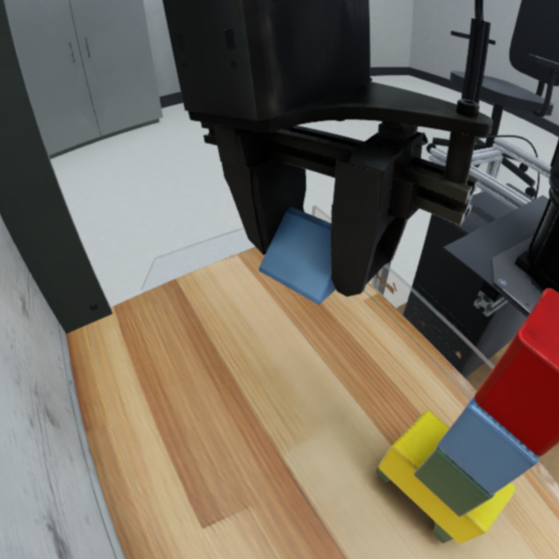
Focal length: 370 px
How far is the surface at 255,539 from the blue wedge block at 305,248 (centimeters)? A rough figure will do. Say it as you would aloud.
fifteen centimetres
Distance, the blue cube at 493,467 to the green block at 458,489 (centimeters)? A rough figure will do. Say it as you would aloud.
three centimetres
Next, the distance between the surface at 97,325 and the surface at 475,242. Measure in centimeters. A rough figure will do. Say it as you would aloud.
thirty-five centimetres
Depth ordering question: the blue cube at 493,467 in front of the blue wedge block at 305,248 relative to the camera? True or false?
true
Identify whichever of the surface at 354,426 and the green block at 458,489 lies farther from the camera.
the surface at 354,426
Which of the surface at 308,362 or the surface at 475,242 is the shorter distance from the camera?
the surface at 308,362
